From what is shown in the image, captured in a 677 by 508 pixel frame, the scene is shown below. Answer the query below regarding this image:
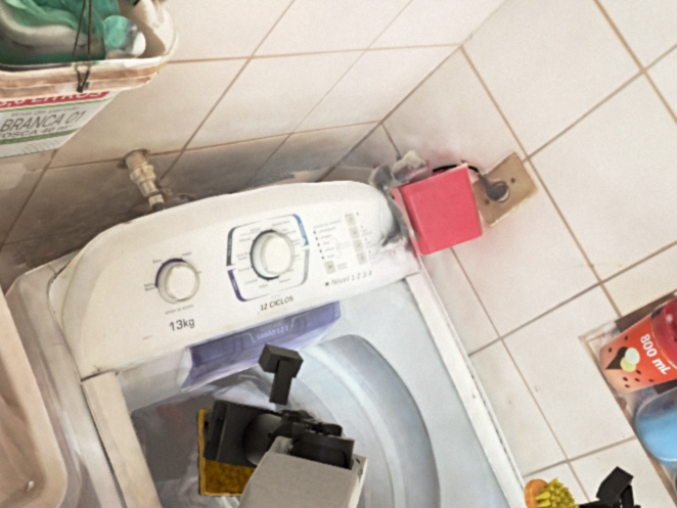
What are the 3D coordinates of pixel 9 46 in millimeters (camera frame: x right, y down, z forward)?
(-218, -138, 542)

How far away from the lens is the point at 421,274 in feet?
4.512

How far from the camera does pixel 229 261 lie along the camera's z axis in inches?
43.80

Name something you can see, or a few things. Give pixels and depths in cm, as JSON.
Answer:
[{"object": "red plastic box", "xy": [429, 209], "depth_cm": 132.2}]

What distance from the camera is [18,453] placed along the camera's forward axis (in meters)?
0.846

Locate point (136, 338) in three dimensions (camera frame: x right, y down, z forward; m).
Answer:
(-0.248, 0.104, 1.016)

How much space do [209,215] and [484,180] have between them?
49.3cm

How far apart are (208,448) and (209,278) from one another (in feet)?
0.788

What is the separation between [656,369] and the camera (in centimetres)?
124.8

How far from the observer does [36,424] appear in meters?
0.837

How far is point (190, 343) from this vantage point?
107.1cm

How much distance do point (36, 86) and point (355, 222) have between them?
77.0 cm

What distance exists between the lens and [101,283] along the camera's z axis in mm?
983

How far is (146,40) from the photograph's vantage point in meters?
0.630
